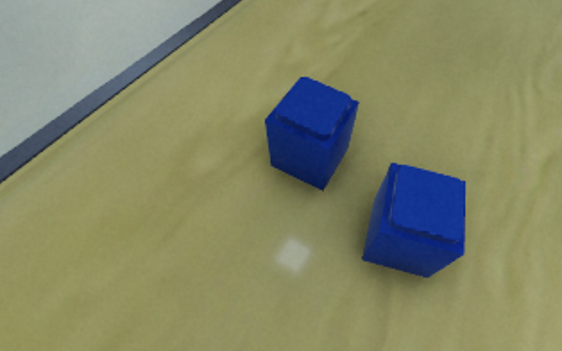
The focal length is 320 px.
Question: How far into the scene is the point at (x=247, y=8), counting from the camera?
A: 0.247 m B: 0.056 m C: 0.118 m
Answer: A

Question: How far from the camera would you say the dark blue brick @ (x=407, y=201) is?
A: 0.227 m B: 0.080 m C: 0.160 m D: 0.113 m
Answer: D

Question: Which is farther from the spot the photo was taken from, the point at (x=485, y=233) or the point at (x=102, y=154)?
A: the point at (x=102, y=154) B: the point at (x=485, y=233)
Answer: A

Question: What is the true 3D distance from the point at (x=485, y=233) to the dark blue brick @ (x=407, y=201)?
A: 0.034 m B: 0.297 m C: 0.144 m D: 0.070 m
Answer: D

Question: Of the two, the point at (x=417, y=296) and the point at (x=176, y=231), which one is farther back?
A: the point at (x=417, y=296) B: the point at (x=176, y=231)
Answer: B

